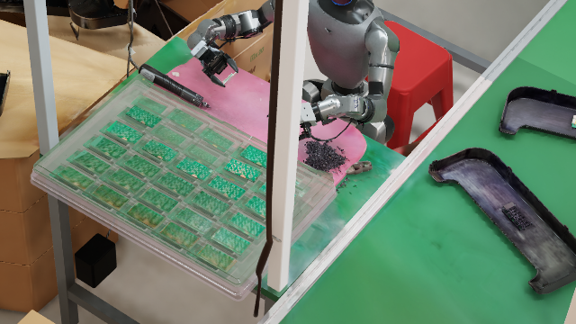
Is the gap between the camera and the black housing at (550,263) smaller than 500 cm? yes
Report the depth value at the tray at (220,141). Report lengths in centimetres. Just the number. 379
How far is it from the tray at (220,141) over to the black housing at (550,263) in centimetres? Just the number. 93
Estimate the distance that separates pixel (441,178) and pixel (400,62). Report lengths in centimetres. Just the number. 89
Estimate the distance between the camera and pixel (258,208). Report lengths in centimetres. Just the number. 362
Where along the depth axis is pixel (361,289), counting from the camera in centimetres? Just the number. 355
Could you tell me how far apart pixel (382,214) and pixel (448,150) really are in centimetres? Just the number. 31
Verify: pixel (448,150) has smaller depth from the camera than pixel (140,2). yes
